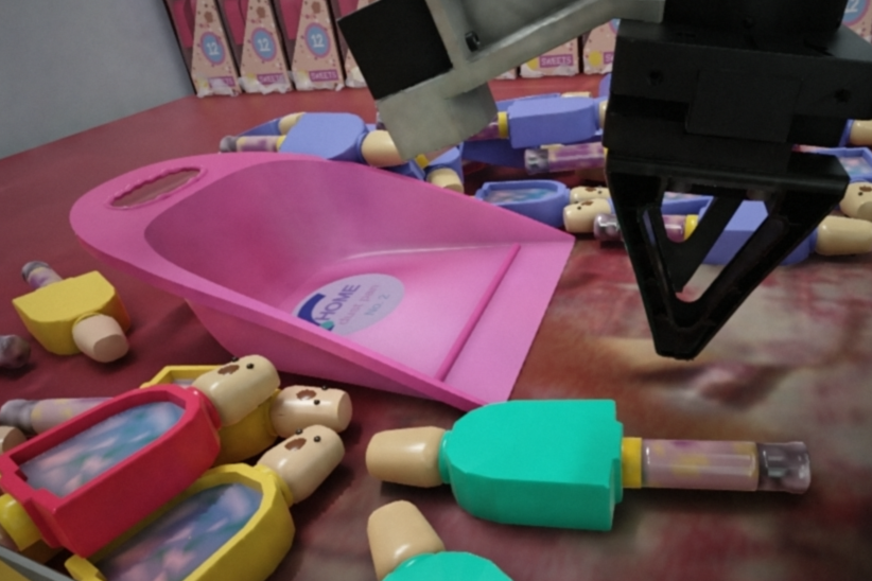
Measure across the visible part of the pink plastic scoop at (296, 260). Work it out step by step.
True span ≈ 29.9 cm
Edge pixels: (73, 205), (540, 322)
Apparent span = sqrt((540 - 73)^2 + (322 - 205)^2) = 481 px
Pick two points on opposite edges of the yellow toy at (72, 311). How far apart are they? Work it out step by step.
True span ≈ 8.1 cm
Edge pixels: (12, 300), (130, 323)
Apparent span = sqrt((130 - 12)^2 + (323 - 300)^2) = 120 px
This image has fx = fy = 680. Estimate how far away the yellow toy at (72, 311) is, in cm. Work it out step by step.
Depth = focal length * true span / apparent span = 680 * 8.1 / 120 = 45.9 cm
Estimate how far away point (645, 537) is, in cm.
27.6
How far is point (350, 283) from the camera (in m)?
0.500
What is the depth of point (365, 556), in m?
0.282
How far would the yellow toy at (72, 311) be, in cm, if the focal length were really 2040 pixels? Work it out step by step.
Depth = focal length * true span / apparent span = 2040 * 8.1 / 120 = 137.7 cm
